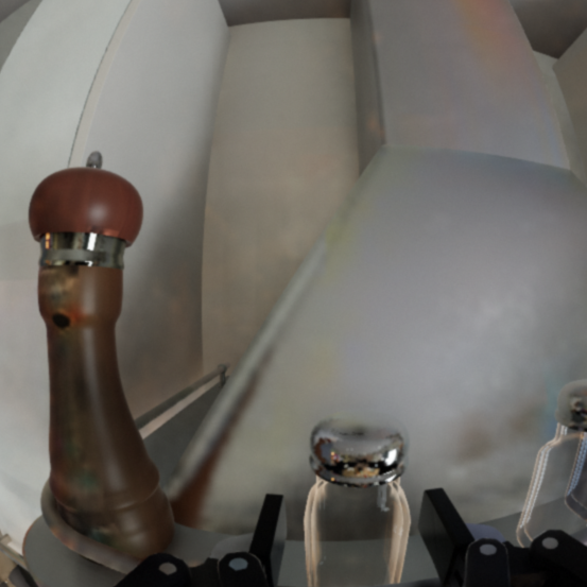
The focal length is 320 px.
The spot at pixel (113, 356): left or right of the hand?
left
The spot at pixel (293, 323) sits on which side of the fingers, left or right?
left
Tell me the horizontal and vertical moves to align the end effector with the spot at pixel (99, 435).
left: 119 millimeters / up: 17 millimeters
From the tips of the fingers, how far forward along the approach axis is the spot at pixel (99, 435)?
5 millimeters
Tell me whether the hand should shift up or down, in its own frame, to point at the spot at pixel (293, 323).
up
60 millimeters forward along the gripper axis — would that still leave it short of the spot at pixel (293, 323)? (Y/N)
Y
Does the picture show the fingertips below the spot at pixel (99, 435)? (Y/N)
Y
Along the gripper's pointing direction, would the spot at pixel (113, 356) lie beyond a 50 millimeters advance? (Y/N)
N
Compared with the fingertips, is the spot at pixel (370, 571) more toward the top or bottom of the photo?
bottom
